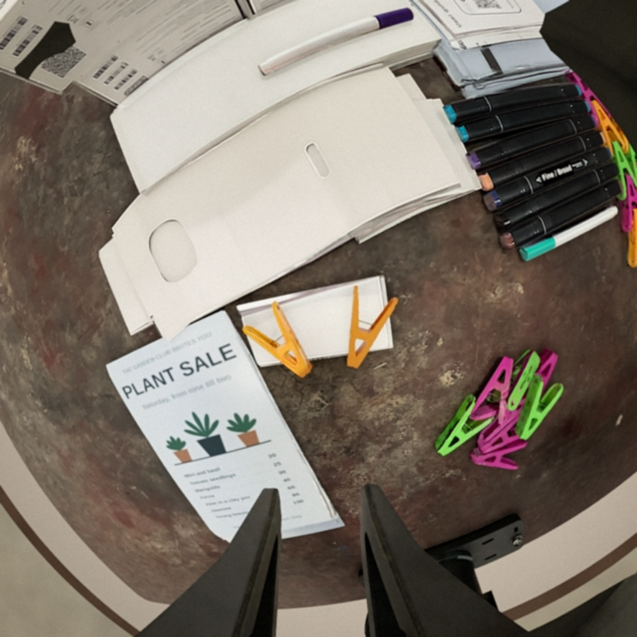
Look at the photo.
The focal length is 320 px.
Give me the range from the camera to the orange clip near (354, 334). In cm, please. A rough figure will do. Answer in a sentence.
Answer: Relative to the camera, the orange clip near (354, 334) sits at a depth of 21cm.
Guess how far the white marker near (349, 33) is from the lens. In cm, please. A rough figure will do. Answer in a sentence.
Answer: The z-distance from the camera to the white marker near (349, 33) is 16cm.
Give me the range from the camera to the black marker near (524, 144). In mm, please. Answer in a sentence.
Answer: The black marker near (524, 144) has a depth from the camera of 179mm.
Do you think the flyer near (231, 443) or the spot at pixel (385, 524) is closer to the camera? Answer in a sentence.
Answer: From the camera's viewpoint, the closer of the flyer near (231, 443) and the spot at pixel (385, 524) is the spot at pixel (385, 524).
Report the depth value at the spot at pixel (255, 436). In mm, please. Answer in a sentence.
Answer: Relative to the camera, the spot at pixel (255, 436) sits at a depth of 252mm.
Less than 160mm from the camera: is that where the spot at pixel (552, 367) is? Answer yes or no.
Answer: no
